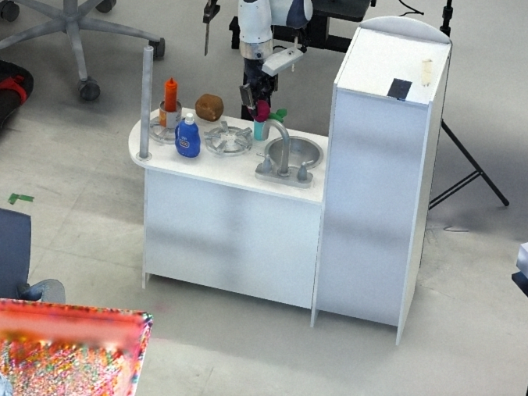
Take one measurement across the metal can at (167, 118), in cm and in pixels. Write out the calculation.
Physical span: about 6.3 cm
Endpoints: (158, 118), (181, 118)
Span in the image = 181 - 158 = 23 px
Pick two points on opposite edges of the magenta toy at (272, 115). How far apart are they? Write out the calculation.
Physical span: about 7.5 cm
Endpoints: (257, 110), (283, 119)
Span in the image = sqrt((283 - 257)^2 + (119 - 110)^2) = 28 px
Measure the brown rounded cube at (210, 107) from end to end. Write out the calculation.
Physical span: about 8.3 cm
Endpoints: (195, 102), (223, 112)
Span in the image = sqrt((223 - 195)^2 + (112 - 102)^2) = 30 px
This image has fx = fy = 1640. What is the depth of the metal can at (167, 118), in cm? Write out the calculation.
Distance = focal length * physical span / span in the image = 1640 * 6.3 / 23 = 449.2 cm
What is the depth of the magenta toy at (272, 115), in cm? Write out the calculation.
Distance = focal length * physical span / span in the image = 1640 * 7.5 / 28 = 439.3 cm
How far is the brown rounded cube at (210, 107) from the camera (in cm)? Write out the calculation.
Distance = focal length * physical span / span in the image = 1640 * 8.3 / 30 = 453.7 cm
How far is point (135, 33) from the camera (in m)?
5.64
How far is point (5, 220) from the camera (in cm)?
369.0
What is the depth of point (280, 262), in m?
4.54
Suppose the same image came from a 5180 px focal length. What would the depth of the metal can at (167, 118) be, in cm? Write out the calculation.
Distance = focal length * physical span / span in the image = 5180 * 6.3 / 23 = 1418.9 cm
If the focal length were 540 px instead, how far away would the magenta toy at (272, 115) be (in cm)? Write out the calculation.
Distance = focal length * physical span / span in the image = 540 * 7.5 / 28 = 144.6 cm
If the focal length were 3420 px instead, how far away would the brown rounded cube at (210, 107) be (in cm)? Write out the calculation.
Distance = focal length * physical span / span in the image = 3420 * 8.3 / 30 = 946.2 cm
